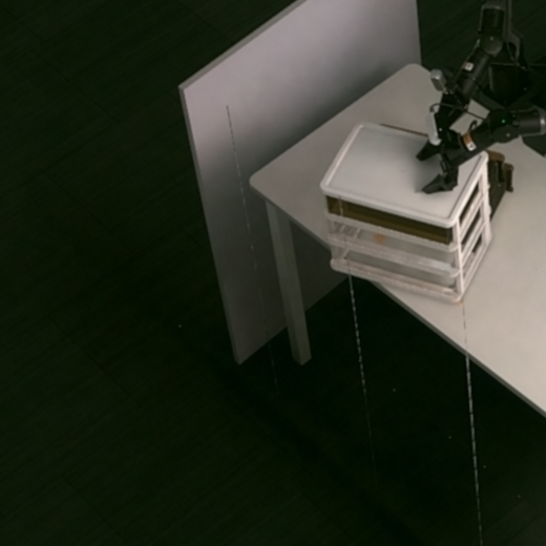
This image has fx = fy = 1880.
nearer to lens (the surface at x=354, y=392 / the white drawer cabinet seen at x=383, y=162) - the white drawer cabinet seen at x=383, y=162
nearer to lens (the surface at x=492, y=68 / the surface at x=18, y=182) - the surface at x=492, y=68
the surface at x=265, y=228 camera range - 5.1 metres
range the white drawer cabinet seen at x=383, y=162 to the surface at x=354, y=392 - 1.1 metres
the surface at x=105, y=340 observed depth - 5.5 metres
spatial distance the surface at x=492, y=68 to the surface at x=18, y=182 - 1.8 metres
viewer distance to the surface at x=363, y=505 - 5.0 metres
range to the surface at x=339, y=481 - 5.1 metres
